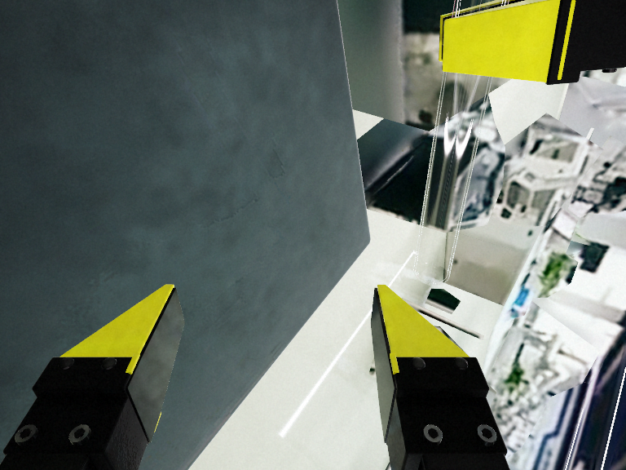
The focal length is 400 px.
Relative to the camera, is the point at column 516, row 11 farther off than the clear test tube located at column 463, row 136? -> No
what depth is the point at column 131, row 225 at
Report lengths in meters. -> 0.292 m
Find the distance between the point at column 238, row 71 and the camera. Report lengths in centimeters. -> 32.5 cm
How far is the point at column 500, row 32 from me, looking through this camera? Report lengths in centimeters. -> 14.2 cm
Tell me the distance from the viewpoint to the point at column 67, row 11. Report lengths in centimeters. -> 22.0 cm
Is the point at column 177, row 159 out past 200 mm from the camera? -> Yes
